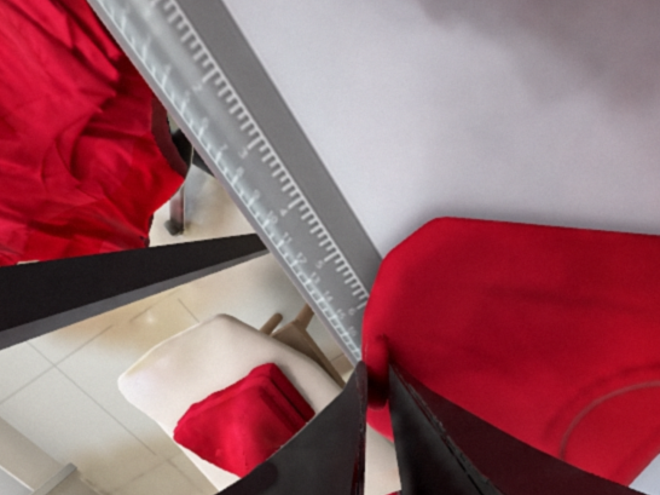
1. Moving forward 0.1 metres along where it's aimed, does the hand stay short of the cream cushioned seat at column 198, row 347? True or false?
True
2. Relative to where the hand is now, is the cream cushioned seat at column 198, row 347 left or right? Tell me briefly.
Easy: left.
